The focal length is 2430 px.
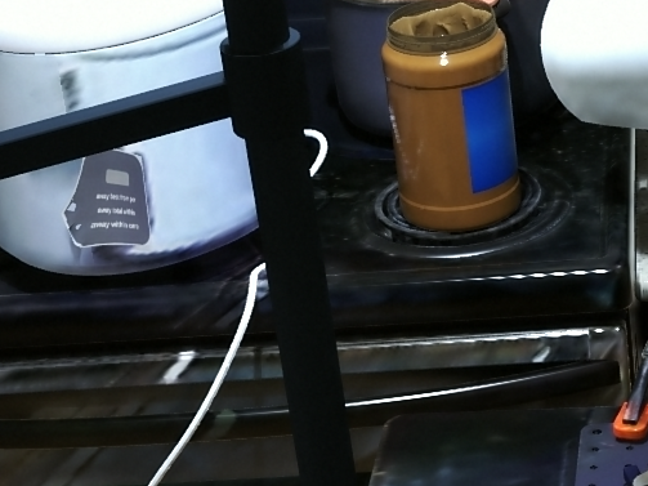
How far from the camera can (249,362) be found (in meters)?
2.007

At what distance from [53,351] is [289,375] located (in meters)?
0.689

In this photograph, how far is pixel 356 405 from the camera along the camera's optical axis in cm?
195.8

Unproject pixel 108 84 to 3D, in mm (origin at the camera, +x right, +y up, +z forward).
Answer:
(-169, 125, 1927)

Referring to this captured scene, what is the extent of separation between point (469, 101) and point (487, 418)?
0.273 m

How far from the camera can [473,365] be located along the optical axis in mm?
1980

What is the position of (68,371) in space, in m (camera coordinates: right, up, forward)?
(-0.212, -0.107, 2.031)

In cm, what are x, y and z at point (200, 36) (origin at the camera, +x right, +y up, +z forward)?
(-9.8, 16.4, 194.6)

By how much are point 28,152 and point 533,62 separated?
0.918m

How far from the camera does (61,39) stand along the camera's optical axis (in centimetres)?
191.0

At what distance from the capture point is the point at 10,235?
80.04 inches

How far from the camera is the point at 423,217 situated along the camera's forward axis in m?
2.029

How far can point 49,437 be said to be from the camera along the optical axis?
1.998m

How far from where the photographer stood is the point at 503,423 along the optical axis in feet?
6.079

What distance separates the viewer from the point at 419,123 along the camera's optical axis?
1987 mm

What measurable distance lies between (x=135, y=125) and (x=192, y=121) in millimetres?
31
